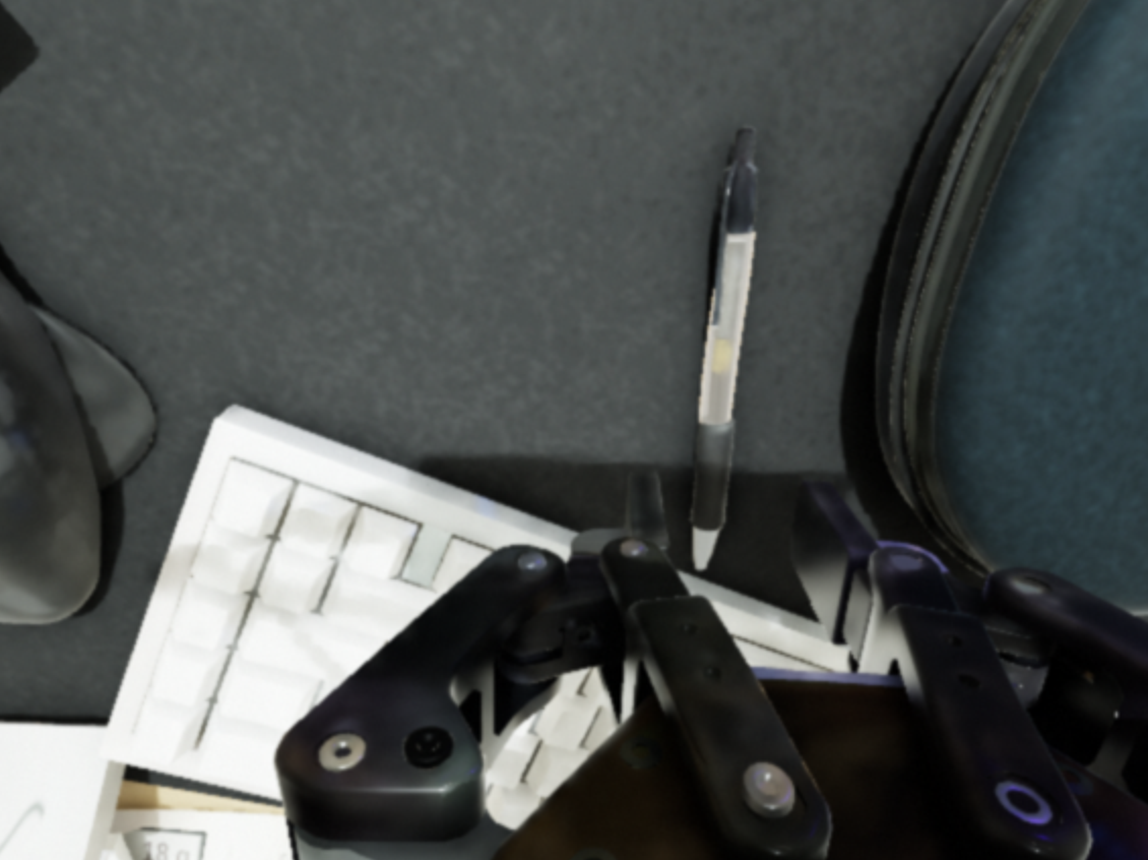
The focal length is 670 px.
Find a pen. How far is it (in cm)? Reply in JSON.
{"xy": [704, 543], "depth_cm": 23.3}
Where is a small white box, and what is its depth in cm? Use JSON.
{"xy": [17, 828], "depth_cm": 22.1}
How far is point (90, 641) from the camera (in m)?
0.23
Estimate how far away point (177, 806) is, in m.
0.27
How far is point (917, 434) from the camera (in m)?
0.19
